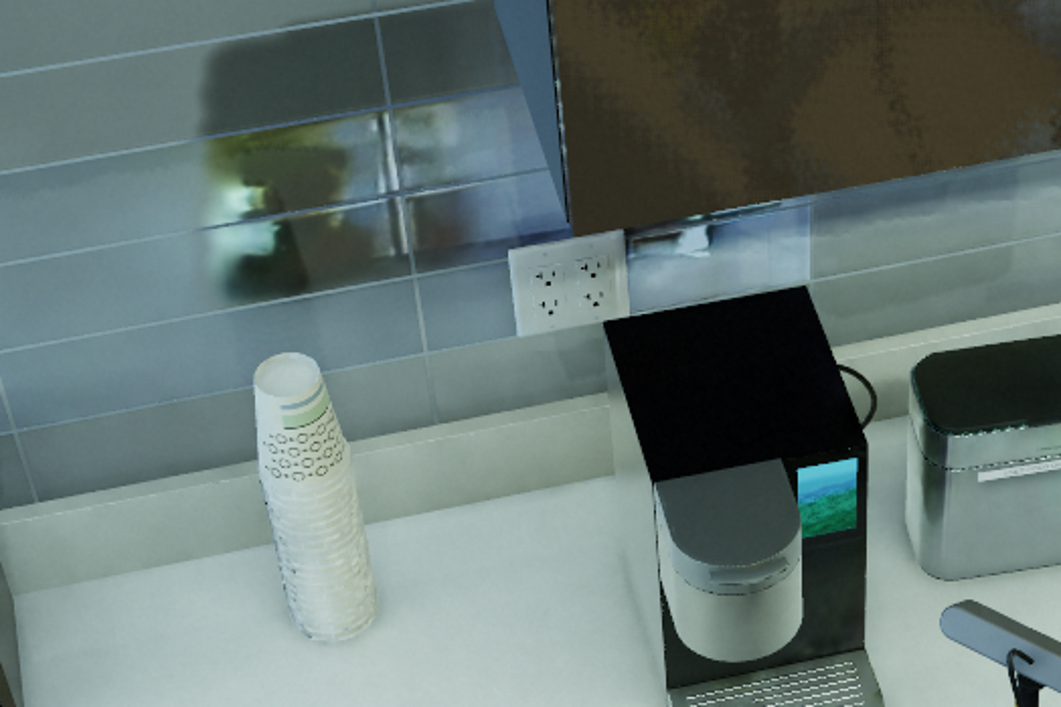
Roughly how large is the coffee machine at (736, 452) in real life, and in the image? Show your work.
Physical size ~ 36.3 cm
Edges: (710, 302), (775, 668)
Size in the image = sqrt((775 - 710)**2 + (668 - 302)**2) = 372 px
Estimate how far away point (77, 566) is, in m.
2.699
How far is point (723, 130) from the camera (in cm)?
214.7
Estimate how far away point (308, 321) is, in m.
2.590
